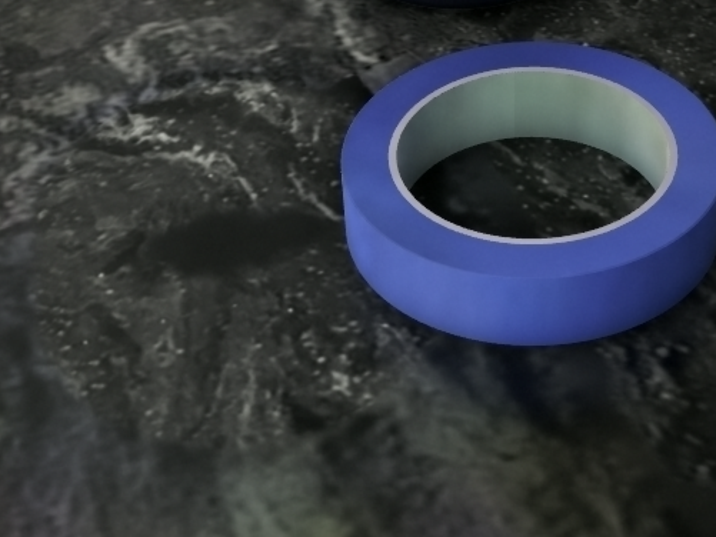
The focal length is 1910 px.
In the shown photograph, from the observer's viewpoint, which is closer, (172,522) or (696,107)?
(172,522)

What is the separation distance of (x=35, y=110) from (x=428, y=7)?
0.134 m

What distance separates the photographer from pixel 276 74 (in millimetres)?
612

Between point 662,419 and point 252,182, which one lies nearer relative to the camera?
point 662,419

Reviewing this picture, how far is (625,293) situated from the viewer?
1.653 ft

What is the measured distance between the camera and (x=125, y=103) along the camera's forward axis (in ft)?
1.988

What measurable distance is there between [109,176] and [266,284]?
0.238ft

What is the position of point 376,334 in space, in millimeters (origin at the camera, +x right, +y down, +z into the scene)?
(5, 18, 518)

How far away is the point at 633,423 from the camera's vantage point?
0.488 meters

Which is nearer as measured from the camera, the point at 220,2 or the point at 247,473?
the point at 247,473

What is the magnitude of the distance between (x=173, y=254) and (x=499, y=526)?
0.138 meters

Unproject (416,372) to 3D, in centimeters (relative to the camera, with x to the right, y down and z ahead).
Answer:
(1.5, 2.7, 50.7)

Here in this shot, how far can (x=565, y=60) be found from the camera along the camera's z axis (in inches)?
22.27

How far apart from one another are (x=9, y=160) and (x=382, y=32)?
0.130m

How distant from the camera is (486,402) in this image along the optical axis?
49.7cm

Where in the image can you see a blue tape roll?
[445, 297]

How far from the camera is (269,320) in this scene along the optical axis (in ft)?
1.723

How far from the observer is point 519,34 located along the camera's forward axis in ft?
2.037
